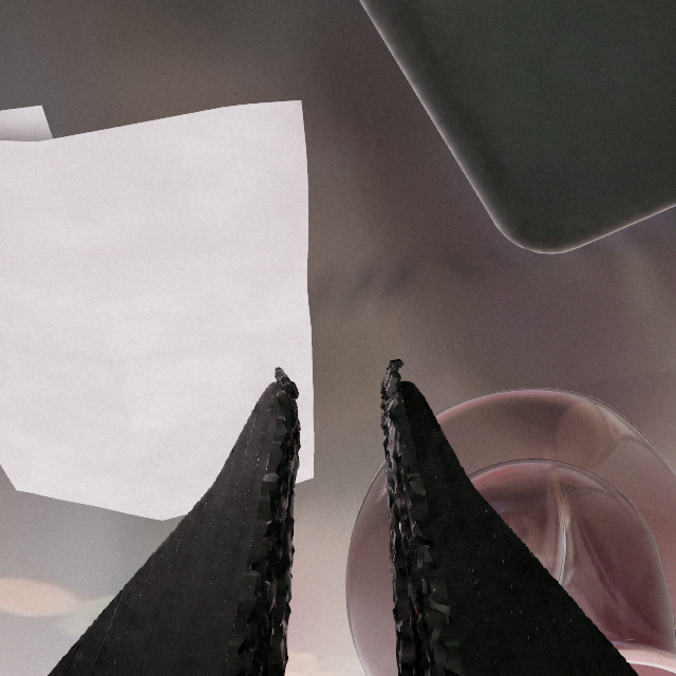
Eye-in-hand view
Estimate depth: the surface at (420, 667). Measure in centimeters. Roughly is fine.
12
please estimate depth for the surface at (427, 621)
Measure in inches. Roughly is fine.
3
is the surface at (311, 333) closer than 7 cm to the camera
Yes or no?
No
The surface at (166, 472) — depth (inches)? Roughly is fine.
7
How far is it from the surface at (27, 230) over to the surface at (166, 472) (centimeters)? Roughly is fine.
7
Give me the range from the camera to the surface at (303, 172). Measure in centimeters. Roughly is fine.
13
